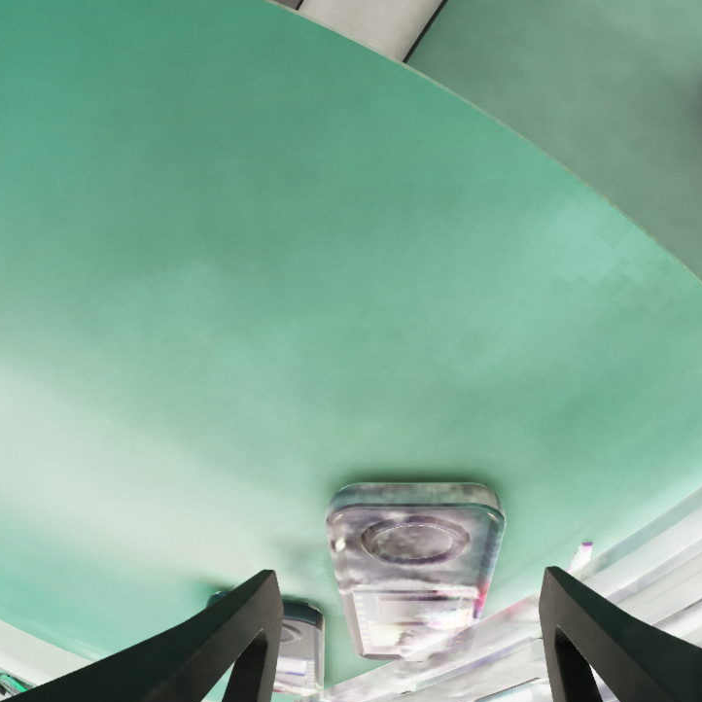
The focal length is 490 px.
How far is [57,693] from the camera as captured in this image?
4.6 centimetres

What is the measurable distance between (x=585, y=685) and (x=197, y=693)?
0.07 metres

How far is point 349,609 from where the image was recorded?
0.484 ft

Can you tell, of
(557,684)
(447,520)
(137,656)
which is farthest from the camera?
(447,520)

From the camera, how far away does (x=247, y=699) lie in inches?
3.26

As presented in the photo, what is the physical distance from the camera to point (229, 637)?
7.6 centimetres

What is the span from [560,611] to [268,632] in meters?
0.06

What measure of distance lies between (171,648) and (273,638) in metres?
0.04

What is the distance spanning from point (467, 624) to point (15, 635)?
34.8cm

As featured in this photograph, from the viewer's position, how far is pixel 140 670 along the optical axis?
0.06 m

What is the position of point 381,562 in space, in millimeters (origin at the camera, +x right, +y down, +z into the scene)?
(8, 60, 131)

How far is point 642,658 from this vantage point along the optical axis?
0.05 m

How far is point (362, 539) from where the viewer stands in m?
0.12

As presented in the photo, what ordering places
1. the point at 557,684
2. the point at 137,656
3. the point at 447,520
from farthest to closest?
the point at 447,520, the point at 557,684, the point at 137,656

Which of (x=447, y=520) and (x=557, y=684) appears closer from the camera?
(x=557, y=684)

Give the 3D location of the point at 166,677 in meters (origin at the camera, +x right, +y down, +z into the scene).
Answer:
(-0.027, 0.044, 0.055)

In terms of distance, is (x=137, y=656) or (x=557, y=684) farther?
(x=557, y=684)

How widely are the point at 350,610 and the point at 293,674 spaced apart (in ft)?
0.29

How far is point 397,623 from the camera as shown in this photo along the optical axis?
6.04 inches

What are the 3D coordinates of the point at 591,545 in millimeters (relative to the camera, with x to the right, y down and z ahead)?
(73, 60, 130)

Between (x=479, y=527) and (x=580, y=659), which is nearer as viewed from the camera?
(x=580, y=659)

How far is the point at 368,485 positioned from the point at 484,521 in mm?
31

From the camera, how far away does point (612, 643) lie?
0.193 feet
